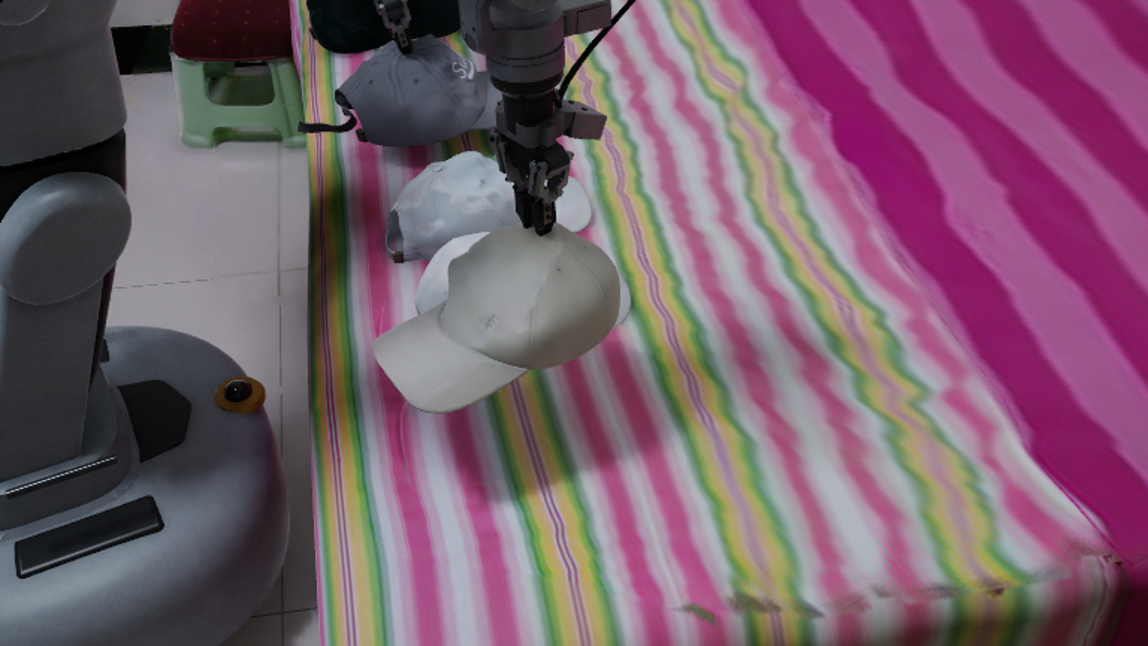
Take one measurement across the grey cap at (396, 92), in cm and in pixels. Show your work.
Physical span ≈ 15.2 cm
Edges: (388, 43), (405, 146)
Span in pixels = √((405 − 388)² + (146 − 43)²) = 104 px
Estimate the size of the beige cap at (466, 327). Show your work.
Physical span ≈ 25.8 cm
Edges: (382, 370), (608, 257)
Span in pixels = √((608 − 382)² + (370 − 257)²) = 253 px
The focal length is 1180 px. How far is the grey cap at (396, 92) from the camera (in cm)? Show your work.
Distance = focal length × physical span ÷ span in pixels = 1180 × 15.2 ÷ 104 = 172.5 cm
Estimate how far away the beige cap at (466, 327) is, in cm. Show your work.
Distance = focal length × physical span ÷ span in pixels = 1180 × 25.8 ÷ 253 = 120.3 cm
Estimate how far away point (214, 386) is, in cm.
170.4
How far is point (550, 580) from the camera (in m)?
1.195
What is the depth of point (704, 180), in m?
1.709
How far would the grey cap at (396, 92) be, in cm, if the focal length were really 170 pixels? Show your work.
Distance = focal length × physical span ÷ span in pixels = 170 × 15.2 ÷ 104 = 24.8 cm
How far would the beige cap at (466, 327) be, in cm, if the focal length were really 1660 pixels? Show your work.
Distance = focal length × physical span ÷ span in pixels = 1660 × 25.8 ÷ 253 = 169.3 cm
